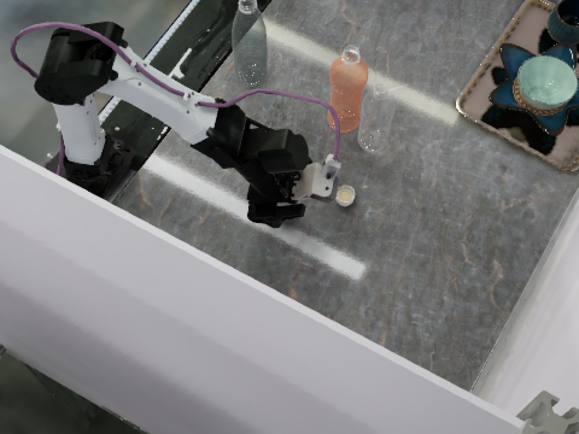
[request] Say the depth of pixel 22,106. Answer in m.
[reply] 1.70 metres
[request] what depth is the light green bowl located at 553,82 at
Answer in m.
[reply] 1.70 metres
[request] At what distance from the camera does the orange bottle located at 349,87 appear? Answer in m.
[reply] 1.53 metres
